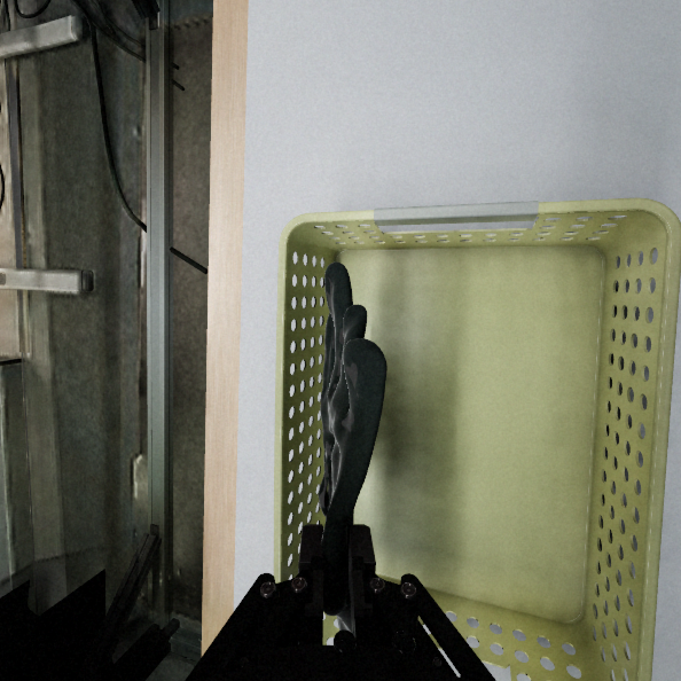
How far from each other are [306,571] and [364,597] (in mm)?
23

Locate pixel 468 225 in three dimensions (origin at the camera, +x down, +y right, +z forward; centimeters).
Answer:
(-8.4, 9.1, 29.4)

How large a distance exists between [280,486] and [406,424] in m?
0.108

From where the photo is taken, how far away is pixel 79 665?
109.0cm

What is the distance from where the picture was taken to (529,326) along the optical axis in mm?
290

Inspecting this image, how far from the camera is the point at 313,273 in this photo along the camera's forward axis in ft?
0.959

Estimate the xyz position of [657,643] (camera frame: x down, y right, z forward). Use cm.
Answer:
(19.8, 20.7, 29.5)

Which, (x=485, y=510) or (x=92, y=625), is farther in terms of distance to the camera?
(x=92, y=625)

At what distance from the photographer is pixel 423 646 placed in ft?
0.402

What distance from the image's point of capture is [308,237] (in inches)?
10.70

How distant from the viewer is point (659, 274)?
7.94 inches

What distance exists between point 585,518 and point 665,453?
11.3cm

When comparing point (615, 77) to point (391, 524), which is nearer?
point (615, 77)

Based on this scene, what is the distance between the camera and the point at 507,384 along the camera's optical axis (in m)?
0.299

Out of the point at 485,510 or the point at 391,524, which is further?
the point at 391,524

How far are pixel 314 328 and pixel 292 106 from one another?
0.604ft

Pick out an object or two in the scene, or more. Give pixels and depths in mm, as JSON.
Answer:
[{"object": "green plastic basket", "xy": [449, 511], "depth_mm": 322}]

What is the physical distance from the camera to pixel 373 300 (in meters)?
0.319
